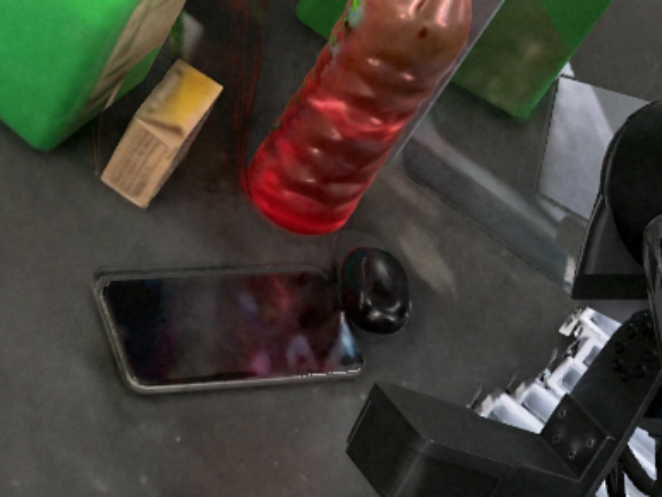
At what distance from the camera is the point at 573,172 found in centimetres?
157.6

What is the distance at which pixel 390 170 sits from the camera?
1497mm

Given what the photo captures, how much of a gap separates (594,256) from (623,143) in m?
0.048

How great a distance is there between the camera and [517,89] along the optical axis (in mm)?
1567

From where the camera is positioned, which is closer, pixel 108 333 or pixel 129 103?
pixel 108 333

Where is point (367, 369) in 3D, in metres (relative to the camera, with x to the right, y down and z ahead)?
(0.024, 0.079, 1.374)

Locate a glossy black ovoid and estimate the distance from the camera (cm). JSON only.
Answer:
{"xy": [378, 299], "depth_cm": 137.4}

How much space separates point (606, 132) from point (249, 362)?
430 mm

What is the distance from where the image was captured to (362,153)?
135.1cm

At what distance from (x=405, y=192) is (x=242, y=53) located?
0.507 ft

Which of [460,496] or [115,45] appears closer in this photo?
[460,496]

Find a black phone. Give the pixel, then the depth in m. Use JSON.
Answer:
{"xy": [240, 335], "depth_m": 1.332}

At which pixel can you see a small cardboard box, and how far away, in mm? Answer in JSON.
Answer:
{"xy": [155, 119], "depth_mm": 1330}

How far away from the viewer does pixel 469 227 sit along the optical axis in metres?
1.496

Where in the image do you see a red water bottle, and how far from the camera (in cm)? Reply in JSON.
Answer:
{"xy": [385, 41], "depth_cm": 127.9}

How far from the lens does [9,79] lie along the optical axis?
134.3 cm

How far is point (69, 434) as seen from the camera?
4.081 feet

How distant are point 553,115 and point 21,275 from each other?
1.600ft

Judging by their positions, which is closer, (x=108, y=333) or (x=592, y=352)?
(x=108, y=333)

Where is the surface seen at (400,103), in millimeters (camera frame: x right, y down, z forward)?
(44, -91, 1314)

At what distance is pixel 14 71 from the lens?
1337 millimetres
